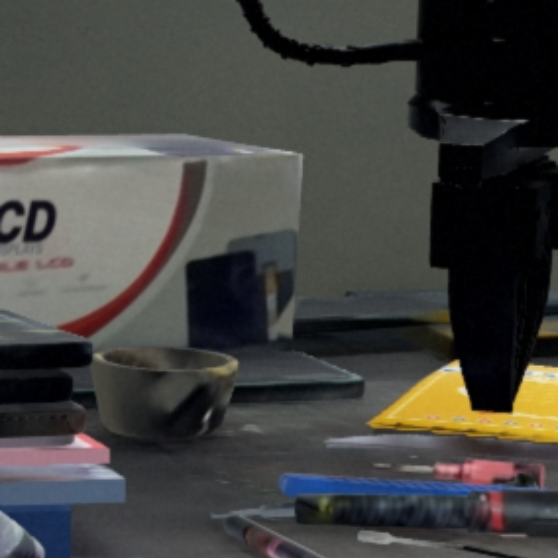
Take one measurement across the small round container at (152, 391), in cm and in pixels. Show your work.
Physical size ≈ 5.3 cm
Edge pixels: (94, 391), (231, 391)
Size in pixels = 231 - 94 = 137 px
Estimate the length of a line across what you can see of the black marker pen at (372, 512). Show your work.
Physical size ≈ 7.3 cm
Edge pixels: (294, 512), (497, 512)
Size in pixels = 497 - 294 = 203 px
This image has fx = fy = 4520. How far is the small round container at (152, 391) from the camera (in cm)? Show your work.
Depth = focal length × physical size / size in pixels = 4520 × 5.3 / 137 = 174.9 cm
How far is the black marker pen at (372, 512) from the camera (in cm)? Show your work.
Depth = focal length × physical size / size in pixels = 4520 × 7.3 / 203 = 162.5 cm
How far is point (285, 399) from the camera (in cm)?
184.5
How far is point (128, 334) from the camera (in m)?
1.895
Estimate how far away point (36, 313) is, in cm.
187.5
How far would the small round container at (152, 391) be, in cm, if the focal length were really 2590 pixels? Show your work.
Depth = focal length × physical size / size in pixels = 2590 × 5.3 / 137 = 100.2 cm
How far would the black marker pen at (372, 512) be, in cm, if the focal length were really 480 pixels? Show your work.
Depth = focal length × physical size / size in pixels = 480 × 7.3 / 203 = 17.3 cm
